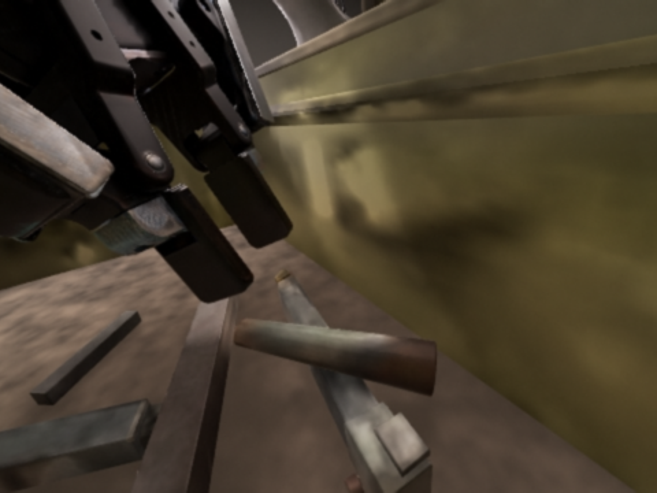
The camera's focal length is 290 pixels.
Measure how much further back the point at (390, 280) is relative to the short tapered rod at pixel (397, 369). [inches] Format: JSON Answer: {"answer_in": 2.9}
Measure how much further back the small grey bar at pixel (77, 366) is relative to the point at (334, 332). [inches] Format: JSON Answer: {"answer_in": 2.1}
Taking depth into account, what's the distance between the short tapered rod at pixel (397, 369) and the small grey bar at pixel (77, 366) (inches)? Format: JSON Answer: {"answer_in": 7.6}
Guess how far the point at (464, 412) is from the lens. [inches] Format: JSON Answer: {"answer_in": 5.3}
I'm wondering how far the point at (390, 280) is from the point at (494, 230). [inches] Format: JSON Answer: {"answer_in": 3.4}
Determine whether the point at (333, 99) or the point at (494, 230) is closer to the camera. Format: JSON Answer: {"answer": "point at (494, 230)"}
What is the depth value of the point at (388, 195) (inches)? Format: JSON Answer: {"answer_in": 6.6}
